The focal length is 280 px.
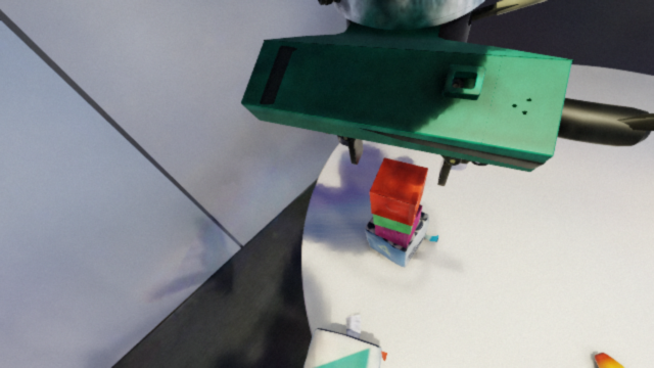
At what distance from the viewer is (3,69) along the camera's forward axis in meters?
0.56

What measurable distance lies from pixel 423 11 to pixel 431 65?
3.6 cm

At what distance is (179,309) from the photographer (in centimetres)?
129.9

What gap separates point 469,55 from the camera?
10.8 centimetres

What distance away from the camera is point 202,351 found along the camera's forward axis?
3.858 ft

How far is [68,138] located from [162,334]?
96.4 cm

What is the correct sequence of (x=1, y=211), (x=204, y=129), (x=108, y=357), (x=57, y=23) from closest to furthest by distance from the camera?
(x=57, y=23) → (x=1, y=211) → (x=204, y=129) → (x=108, y=357)

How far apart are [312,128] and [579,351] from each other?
1.692 feet

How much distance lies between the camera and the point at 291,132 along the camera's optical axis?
1.24m

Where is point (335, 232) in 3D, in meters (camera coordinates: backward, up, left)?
(-0.565, -0.098, -0.018)

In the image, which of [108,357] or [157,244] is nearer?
[157,244]

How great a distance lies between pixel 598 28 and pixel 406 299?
937 millimetres

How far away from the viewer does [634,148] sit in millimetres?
558

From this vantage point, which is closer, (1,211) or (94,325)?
(1,211)

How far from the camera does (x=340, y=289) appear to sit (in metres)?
0.50

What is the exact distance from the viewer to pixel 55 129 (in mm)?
668

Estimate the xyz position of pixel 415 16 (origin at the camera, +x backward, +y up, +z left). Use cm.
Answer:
(-13.1, 7.8, -4.1)
